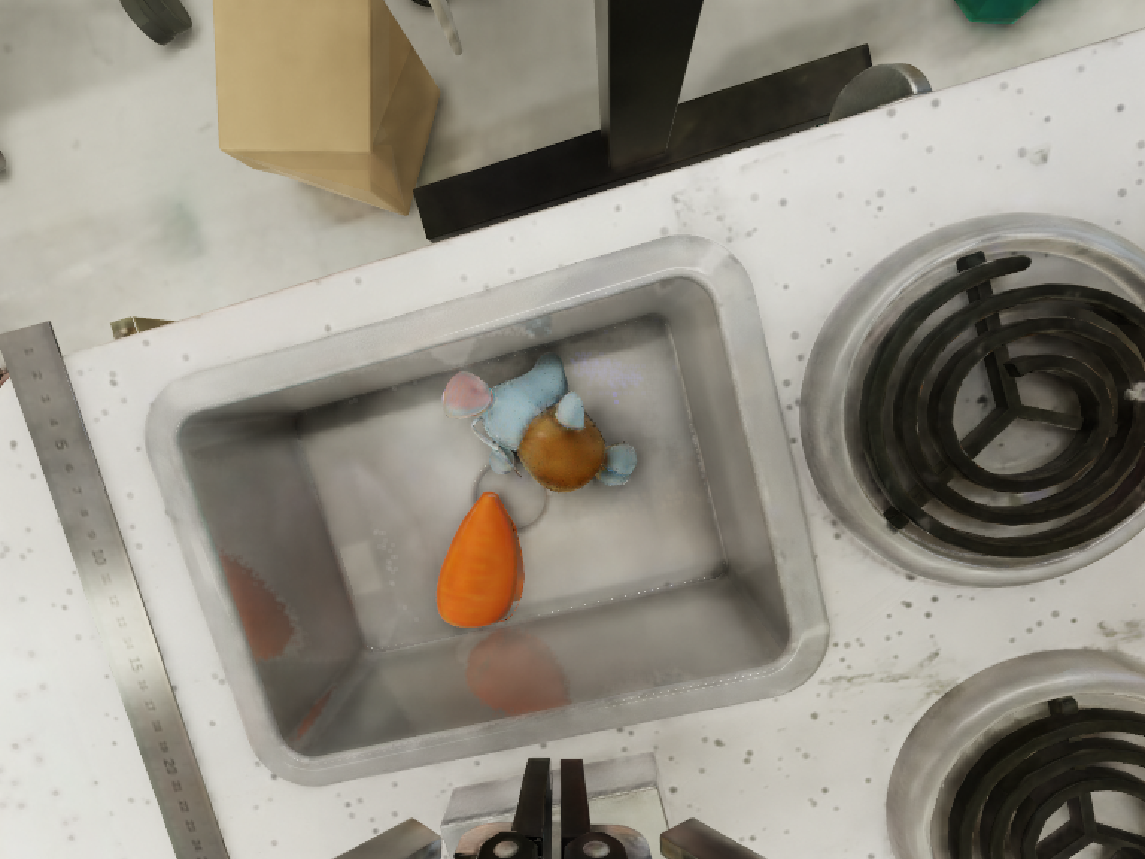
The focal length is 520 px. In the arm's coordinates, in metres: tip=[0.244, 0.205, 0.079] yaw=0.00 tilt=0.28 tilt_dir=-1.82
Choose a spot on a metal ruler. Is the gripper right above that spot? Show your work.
Metal ruler: pixel (42, 395)
Going straight down, the gripper lands at: (583, 579)
Offset right in the picture ≈ -0.223 m
Offset up in the picture ≈ 0.102 m
Picture right, in the arm's axes = (cos(yaw), sin(yaw)) = (cos(0.00), sin(0.00)) = (1.000, 0.000)
Picture up, in the arm's axes = (-sin(yaw), cos(yaw)) = (0.000, 1.000)
Move = offset right · picture right + offset up · picture up = -0.223 · (1.000, 0.000) + 0.102 · (0.000, 1.000) = (-0.223, 0.102) m
Target = tip + move = (0.244, 0.205) + (-0.223, 0.102) = (0.021, 0.307) m
Length of the move = √((-0.223)² + 0.102²) = 0.245 m
Lined up (within 0.02 m)? 0.245 ≥ 0.02, so no
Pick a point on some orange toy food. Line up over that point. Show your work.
Orange toy food: pixel (482, 570)
Going straight down, the gripper lands at: (583, 579)
Offset right in the picture ≈ -0.051 m
Offset up in the picture ≈ 0.011 m
Picture right, in the arm's axes = (cos(yaw), sin(yaw)) = (cos(0.00), sin(0.00)) = (1.000, 0.000)
Picture up, in the arm's axes = (-sin(yaw), cos(yaw)) = (0.000, 1.000)
Move = offset right · picture right + offset up · picture up = -0.051 · (1.000, 0.000) + 0.011 · (0.000, 1.000) = (-0.051, 0.011) m
Target = tip + move = (0.244, 0.205) + (-0.051, 0.011) = (0.193, 0.216) m
Length of the move = √((-0.051)² + 0.011²) = 0.052 m
Lined up to begin with (within 0.02 m)? 0.052 ≥ 0.02, so no
